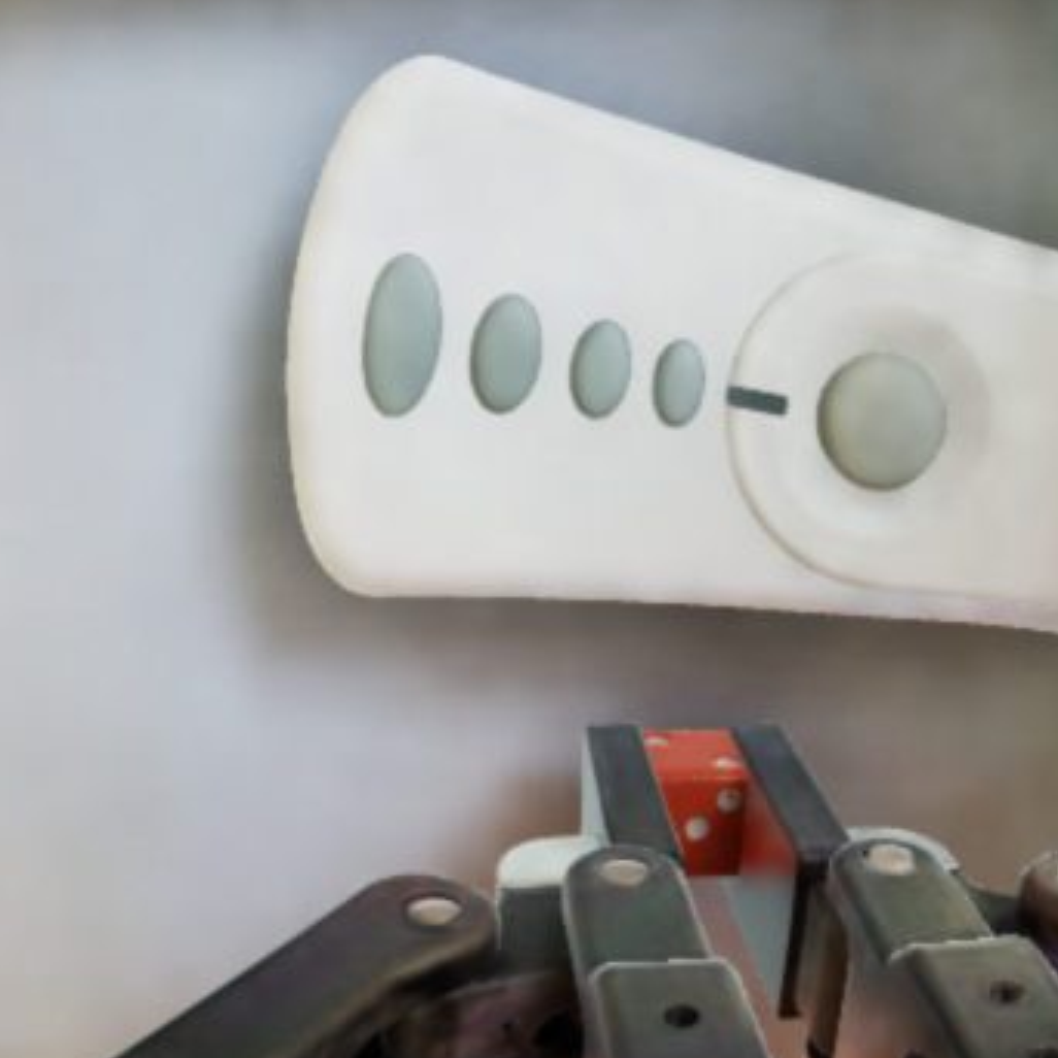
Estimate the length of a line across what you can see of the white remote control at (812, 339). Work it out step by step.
Actual span: about 4.7 cm
Edges: (735, 606), (855, 192)
Span in pixels = sqrt((855 - 735)^2 + (606 - 192)^2) = 431 px
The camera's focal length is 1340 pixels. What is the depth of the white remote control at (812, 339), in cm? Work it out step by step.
Distance from the camera = focal length * actual span / span in pixels = 1340 * 4.7 / 431 = 14.6 cm
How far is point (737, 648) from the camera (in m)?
0.181
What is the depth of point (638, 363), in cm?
13.8
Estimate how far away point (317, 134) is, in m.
0.165
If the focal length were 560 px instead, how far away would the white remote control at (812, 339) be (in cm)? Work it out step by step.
Distance from the camera = focal length * actual span / span in pixels = 560 * 4.7 / 431 = 6.1 cm
